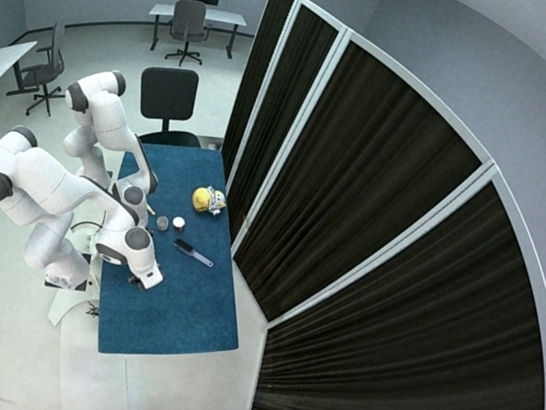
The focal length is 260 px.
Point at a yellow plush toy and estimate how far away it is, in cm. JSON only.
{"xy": [212, 204], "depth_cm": 126.8}
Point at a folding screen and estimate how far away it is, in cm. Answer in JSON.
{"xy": [406, 245], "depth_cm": 70.2}
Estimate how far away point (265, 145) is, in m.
1.361
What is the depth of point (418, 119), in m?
0.572
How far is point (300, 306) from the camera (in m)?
1.357
